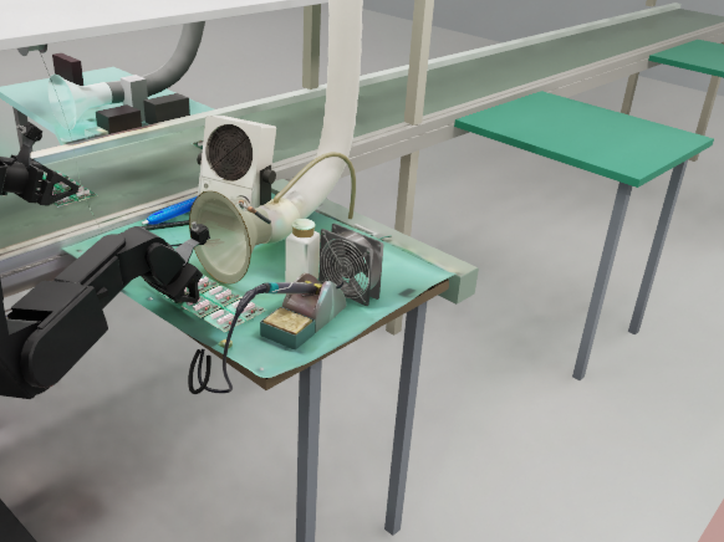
Say whether the soldering iron stand at (x=330, y=300) is located less than 1 m from the camera that shot this. Return a boolean. false
Say whether the spot at pixel (x=16, y=121) is located less than 3 m from the camera that shot this. Return a boolean. true
Say whether the dark grey fan at (x=343, y=245) is located less than 2 m from the camera that shot this. Return a boolean. true
Say whether the black soldering iron cable at (x=240, y=308) is located less than 2 m from the camera that shot this. Return a boolean. true
Say whether the yellow cleaning sponge at (x=280, y=322) is located less than 2 m from the camera that shot this. Return a boolean. true
Say whether the spot at pixel (x=289, y=210) is located less than 0.67 m from the camera that shot this. Return a boolean. false
